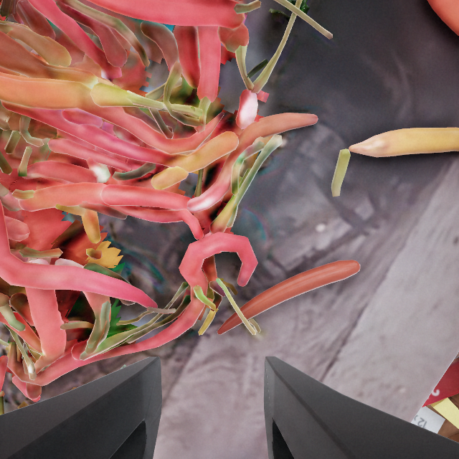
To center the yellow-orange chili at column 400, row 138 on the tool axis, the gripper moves 0.069 m to the right and 0.065 m up.
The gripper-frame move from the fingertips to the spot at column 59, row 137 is 0.061 m to the left, 0.065 m up and 0.053 m forward.
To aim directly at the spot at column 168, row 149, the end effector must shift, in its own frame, up.
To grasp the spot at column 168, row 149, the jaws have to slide left.
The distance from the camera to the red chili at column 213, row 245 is 0.125 m.
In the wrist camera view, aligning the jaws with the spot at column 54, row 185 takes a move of 0.063 m to the left and 0.047 m up.
